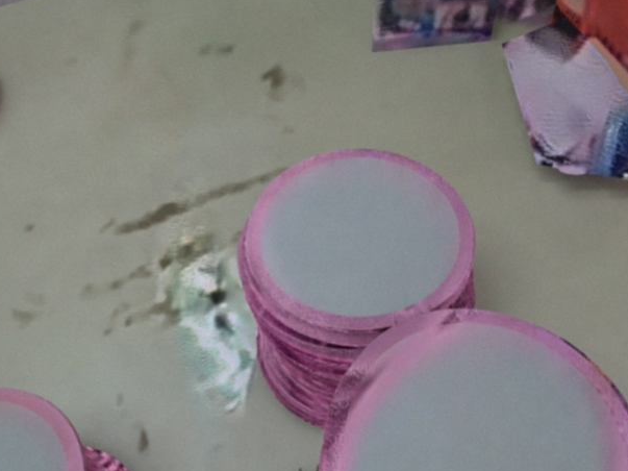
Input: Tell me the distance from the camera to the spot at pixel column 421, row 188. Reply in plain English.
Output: Roughly 552 millimeters.
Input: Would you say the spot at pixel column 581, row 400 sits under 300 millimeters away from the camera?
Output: no
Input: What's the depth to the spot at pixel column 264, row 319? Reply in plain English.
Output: Somewhere near 509 millimeters.
